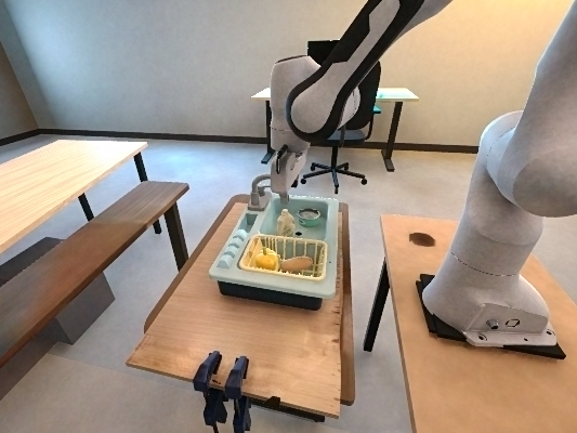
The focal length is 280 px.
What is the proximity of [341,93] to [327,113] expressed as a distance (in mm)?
34

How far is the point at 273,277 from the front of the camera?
57.1 centimetres

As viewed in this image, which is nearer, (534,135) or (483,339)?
(534,135)

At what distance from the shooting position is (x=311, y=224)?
0.817 metres

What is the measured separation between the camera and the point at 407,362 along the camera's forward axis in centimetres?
53.3

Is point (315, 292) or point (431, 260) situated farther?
point (431, 260)

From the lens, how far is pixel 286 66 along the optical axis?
52.0 centimetres

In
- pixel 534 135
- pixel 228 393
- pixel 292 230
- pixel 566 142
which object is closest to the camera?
pixel 566 142

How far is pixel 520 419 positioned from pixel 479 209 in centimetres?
33.1

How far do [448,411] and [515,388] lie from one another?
135 millimetres

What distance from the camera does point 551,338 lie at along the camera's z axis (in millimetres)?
561

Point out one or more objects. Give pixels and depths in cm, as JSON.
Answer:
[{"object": "light blue toy sink", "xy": [250, 224], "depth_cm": 80.4}, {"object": "brown potato", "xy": [296, 263], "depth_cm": 63.8}, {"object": "blue clamp", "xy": [206, 371], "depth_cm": 44.0}, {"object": "white cleaner bottle", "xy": [284, 230], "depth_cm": 73.6}, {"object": "yellow bell pepper", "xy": [270, 256], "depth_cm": 59.4}]

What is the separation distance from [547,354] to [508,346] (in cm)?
6.1

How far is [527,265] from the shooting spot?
2.538 feet

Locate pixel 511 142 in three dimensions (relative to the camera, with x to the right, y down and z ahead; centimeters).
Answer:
(30.3, -10.2, 40.7)

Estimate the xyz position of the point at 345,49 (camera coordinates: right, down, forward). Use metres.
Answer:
(0.081, -0.240, 0.407)

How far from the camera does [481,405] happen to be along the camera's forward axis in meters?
0.477

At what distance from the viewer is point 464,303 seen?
549mm
